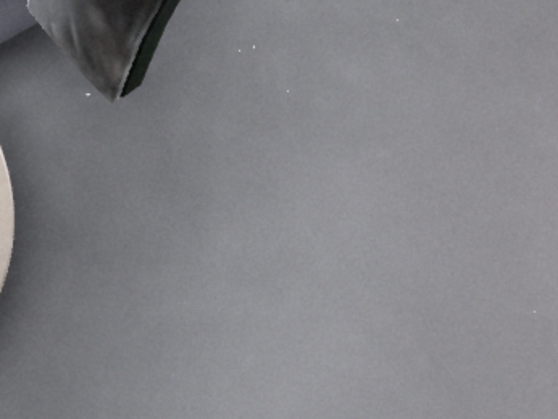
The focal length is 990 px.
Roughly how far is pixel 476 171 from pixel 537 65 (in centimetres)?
3.9

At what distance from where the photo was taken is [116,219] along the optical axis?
0.575 feet

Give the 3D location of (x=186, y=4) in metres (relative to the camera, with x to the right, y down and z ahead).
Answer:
(-0.019, -0.041, 0.203)

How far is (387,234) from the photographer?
0.648ft

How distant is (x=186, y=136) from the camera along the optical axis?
0.620ft

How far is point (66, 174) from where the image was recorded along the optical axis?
0.17 metres

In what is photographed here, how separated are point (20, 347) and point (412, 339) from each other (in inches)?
2.91

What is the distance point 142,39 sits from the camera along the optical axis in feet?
0.48

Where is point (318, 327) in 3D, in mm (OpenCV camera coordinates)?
(7, 22, 182)

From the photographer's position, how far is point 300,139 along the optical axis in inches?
7.85

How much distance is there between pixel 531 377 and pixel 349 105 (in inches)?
2.62

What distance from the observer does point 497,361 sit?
0.19 metres

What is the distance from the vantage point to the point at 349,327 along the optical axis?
7.26 inches

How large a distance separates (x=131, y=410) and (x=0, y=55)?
6.9cm

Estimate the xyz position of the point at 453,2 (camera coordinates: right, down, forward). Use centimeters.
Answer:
(4.0, -4.8, 23.5)

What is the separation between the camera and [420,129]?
0.21m
